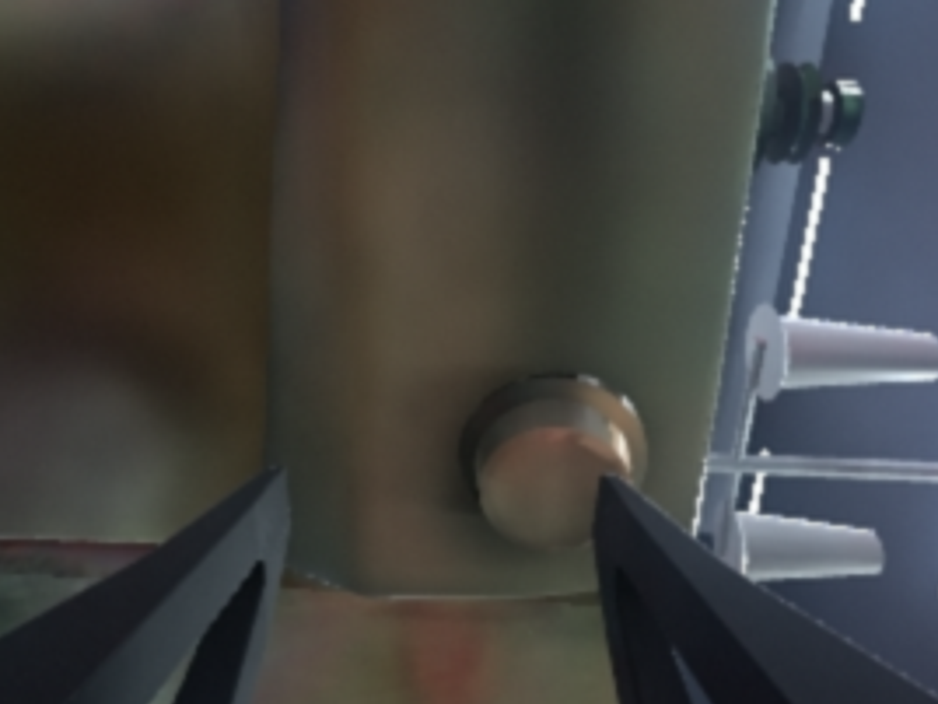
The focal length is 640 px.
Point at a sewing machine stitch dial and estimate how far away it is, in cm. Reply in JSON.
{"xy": [558, 446], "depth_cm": 12.0}
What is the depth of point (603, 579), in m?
0.105
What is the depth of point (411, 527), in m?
0.141
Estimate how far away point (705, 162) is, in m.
0.118
